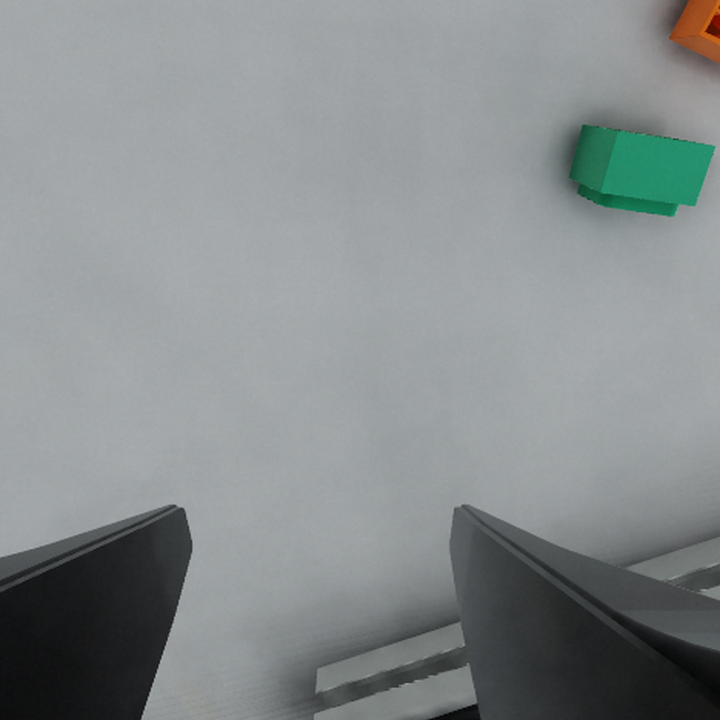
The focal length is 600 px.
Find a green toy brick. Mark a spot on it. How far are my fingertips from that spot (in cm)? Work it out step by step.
Where the fingertips would meet: pixel (320, 524), depth ≈ 10.9 cm
Green toy brick: pixel (636, 174), depth ≈ 19.1 cm
Ahead = object depth - fingertip depth = 19.1 - 10.9 = 8.2 cm
Right of the fingertips ≈ 9.5 cm
Down from the fingertips ≈ -8.2 cm
Total distance = √(ahead² + right² + down²) = √(8.2² + 9.5² + (-8.2)²) = 15.0 cm
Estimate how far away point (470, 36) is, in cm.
20.7
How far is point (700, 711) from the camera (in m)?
0.034
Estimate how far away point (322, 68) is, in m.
0.210
